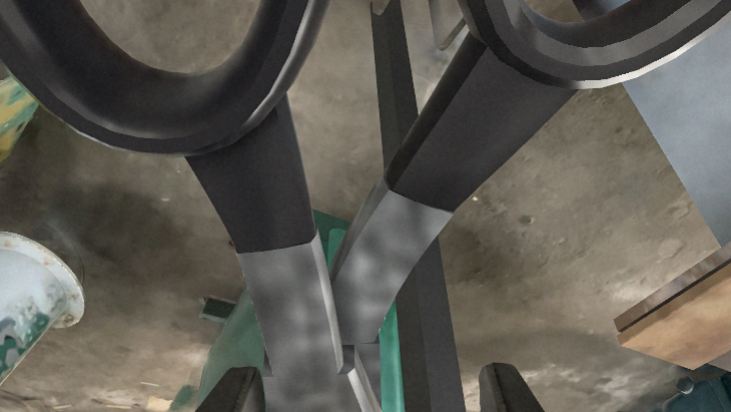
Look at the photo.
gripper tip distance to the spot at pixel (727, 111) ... 9 in.
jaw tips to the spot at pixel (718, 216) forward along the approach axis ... 5 in.
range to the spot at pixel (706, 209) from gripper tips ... 8 in.
